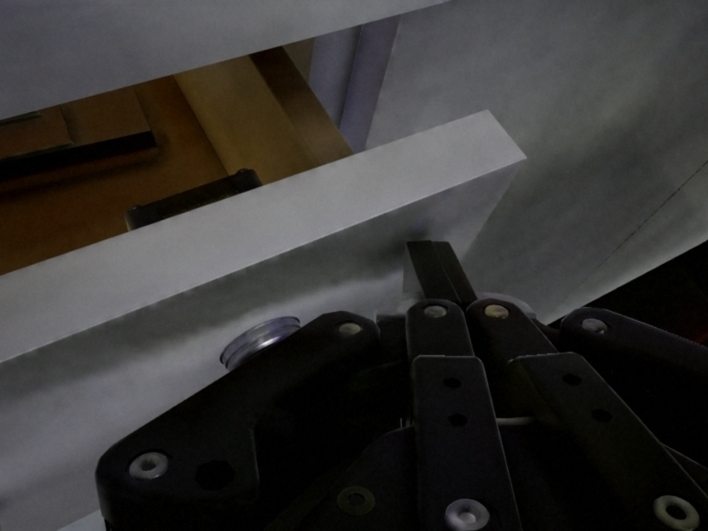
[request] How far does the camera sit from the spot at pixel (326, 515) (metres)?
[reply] I'd estimate 0.082 m.
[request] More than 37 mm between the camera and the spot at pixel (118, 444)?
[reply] yes
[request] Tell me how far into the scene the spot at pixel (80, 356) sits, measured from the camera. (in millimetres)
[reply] The spot at pixel (80, 356) sits about 129 mm away.
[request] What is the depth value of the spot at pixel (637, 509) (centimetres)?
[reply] Looks like 7.6 cm.
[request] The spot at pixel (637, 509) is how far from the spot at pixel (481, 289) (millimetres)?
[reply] Estimated: 488 mm.
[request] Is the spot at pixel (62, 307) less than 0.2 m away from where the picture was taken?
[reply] yes
